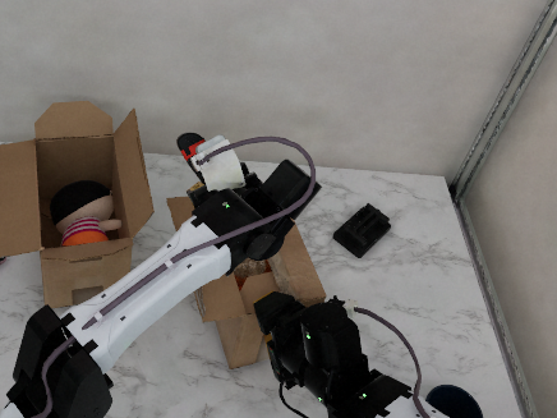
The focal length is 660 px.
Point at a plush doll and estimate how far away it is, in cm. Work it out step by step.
Position in the image: (76, 206)
Edges: (53, 222), (113, 203)
Span in pixels = √((113 - 53)² + (222 - 203)²) = 63 px
Physical span ≈ 10.4 cm
Depth = focal length · physical span / span in pixels = 660 · 10.4 / 63 = 109.0 cm
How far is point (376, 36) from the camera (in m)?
1.211
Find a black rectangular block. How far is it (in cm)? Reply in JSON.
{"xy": [357, 228], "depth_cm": 128.9}
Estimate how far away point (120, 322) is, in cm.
67.0
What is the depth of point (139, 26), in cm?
115.9
